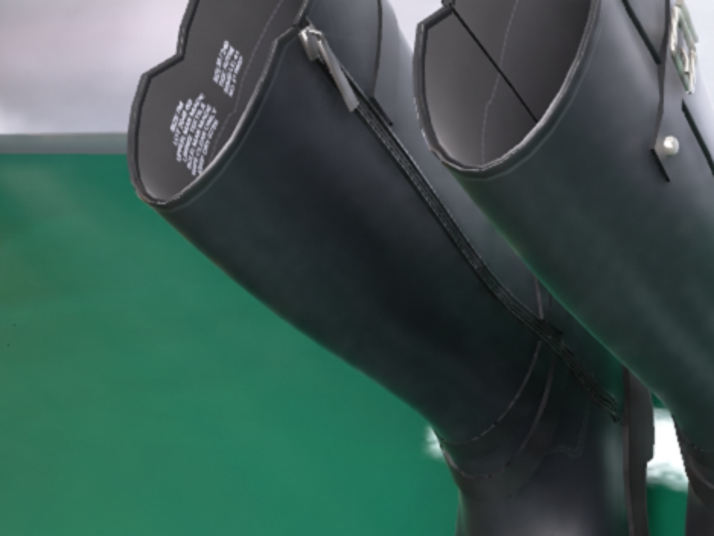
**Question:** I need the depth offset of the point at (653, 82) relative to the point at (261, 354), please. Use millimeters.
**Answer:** -438

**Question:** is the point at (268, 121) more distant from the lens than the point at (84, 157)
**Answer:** No

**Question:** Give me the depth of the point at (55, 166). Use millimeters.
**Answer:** 1070

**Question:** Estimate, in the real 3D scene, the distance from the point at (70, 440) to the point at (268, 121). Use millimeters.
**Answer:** 514

